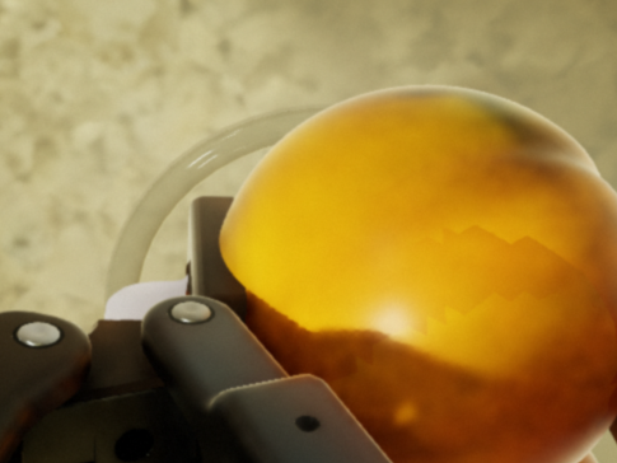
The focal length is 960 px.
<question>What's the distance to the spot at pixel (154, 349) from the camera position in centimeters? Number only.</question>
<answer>11.3</answer>
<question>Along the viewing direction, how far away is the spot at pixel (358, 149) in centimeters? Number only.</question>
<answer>12.7</answer>
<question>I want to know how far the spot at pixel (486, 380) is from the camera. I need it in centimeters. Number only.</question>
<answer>11.8</answer>
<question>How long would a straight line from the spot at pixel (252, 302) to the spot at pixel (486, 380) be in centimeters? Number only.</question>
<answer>3.1</answer>
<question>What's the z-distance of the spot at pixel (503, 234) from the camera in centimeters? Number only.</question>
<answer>11.8</answer>
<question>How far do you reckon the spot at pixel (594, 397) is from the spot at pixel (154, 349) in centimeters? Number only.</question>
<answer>5.5</answer>
